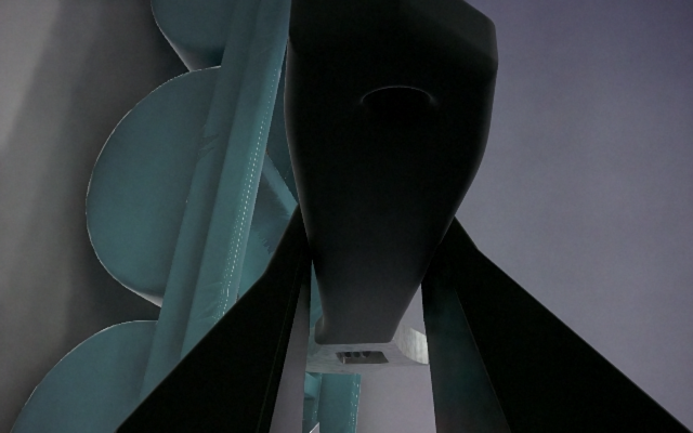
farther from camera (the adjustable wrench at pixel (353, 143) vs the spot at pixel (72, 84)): The spot at pixel (72, 84)
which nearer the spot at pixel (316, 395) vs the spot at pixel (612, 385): The spot at pixel (612, 385)
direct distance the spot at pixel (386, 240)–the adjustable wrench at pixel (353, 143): 3.1 centimetres
